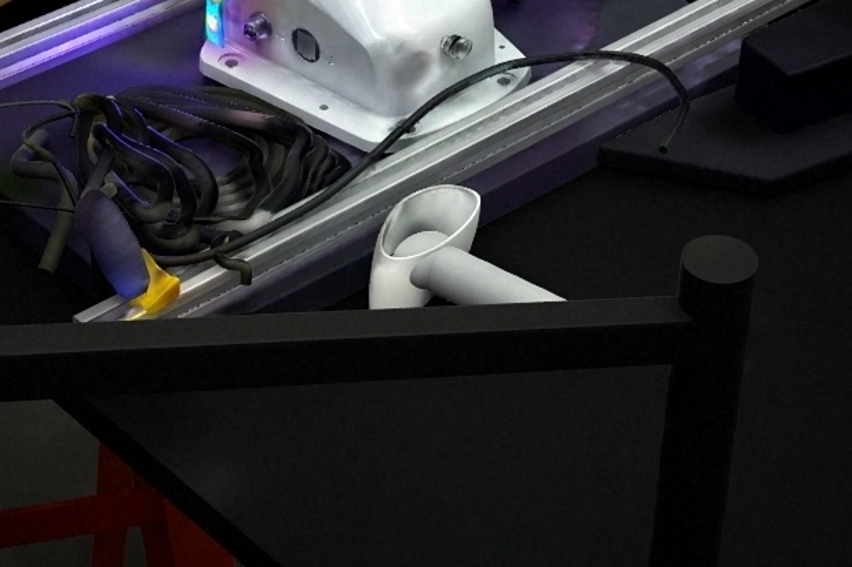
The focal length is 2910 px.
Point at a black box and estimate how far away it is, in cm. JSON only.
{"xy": [793, 62], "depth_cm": 181.8}
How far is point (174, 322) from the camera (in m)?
1.192
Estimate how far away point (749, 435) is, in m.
1.634
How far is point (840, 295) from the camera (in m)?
1.735
